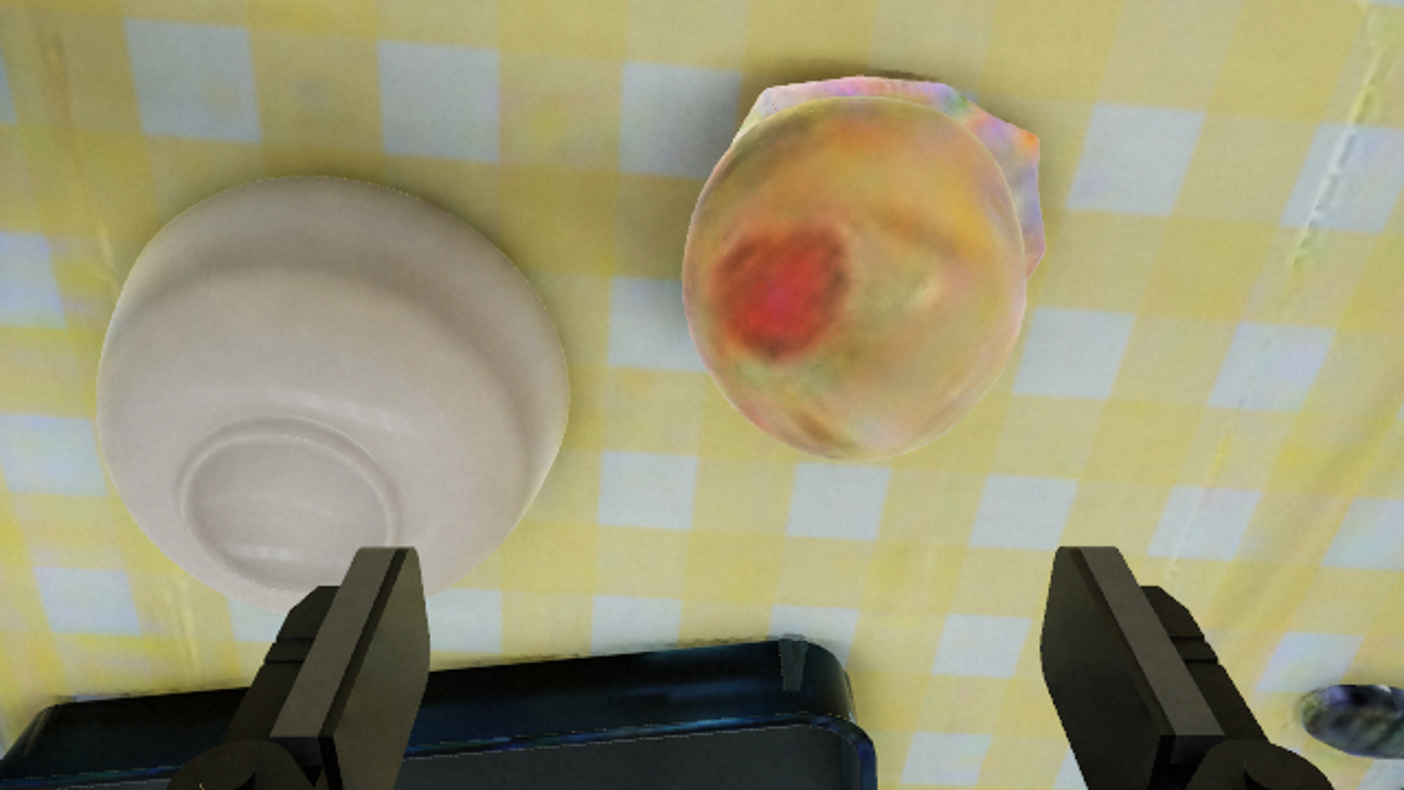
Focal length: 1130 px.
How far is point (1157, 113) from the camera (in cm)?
26.6
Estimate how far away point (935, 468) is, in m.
0.322
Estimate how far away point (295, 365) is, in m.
0.240
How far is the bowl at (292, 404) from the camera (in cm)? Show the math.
Actual size ≈ 10.6 cm
Opposite edges: (120, 296), (532, 502)
Size in pixels = √((532 - 120)² + (502 - 296)²) = 461 px
Distance from the camera = focal length · actual size / size in pixels = 1130 · 10.6 / 461 = 26.0 cm
